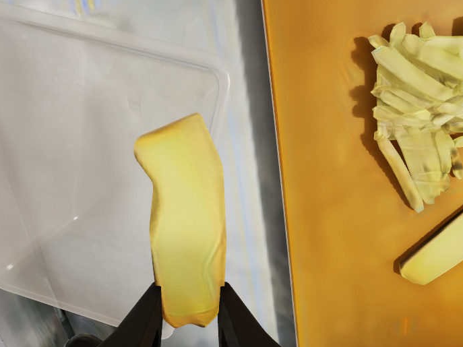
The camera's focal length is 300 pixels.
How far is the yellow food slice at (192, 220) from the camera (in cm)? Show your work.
True size ≈ 2.3 cm
Edge pixels: (149, 228), (225, 215)
Size in pixels = √((225 − 149)² + (228 − 215)²) = 77 px
Distance from the camera = focal length × true size ÷ size in pixels = 300 × 2.3 ÷ 77 = 9.0 cm
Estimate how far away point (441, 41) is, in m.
0.130
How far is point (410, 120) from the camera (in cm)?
14.1
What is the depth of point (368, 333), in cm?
20.5
